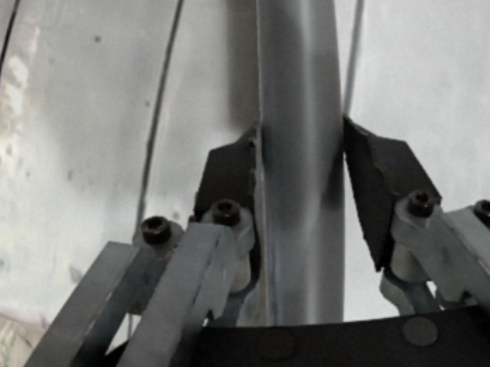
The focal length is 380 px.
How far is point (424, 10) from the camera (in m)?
0.173
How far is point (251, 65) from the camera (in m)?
0.168
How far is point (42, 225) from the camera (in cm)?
16.4
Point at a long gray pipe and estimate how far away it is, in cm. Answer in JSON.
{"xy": [307, 234], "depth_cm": 11.0}
